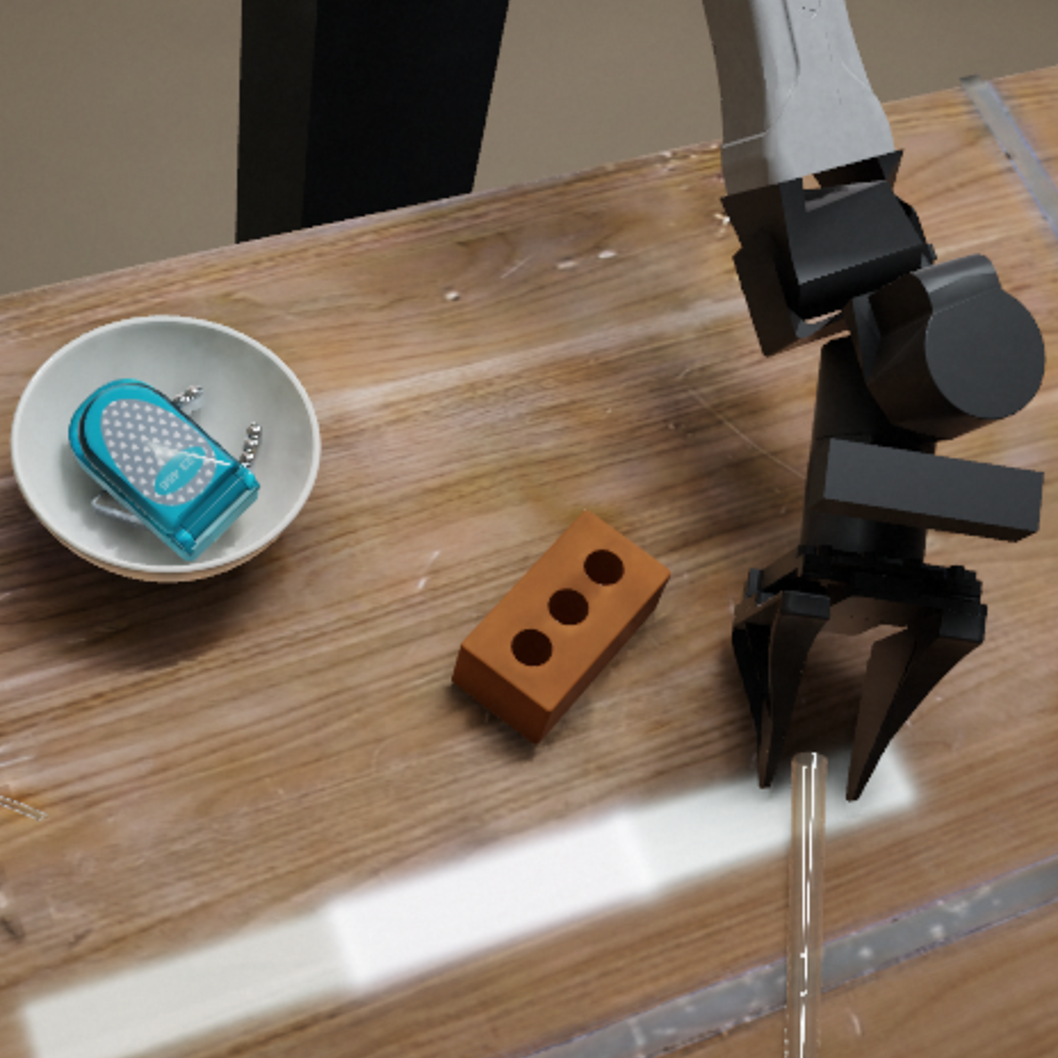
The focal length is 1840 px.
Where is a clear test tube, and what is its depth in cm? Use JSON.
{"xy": [812, 933], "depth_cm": 82.9}
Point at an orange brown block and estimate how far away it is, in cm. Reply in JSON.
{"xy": [555, 612], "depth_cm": 88.7}
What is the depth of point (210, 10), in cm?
222.9
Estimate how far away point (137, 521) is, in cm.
86.3
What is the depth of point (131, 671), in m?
0.859
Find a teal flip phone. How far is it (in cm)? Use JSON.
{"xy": [158, 436], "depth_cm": 84.0}
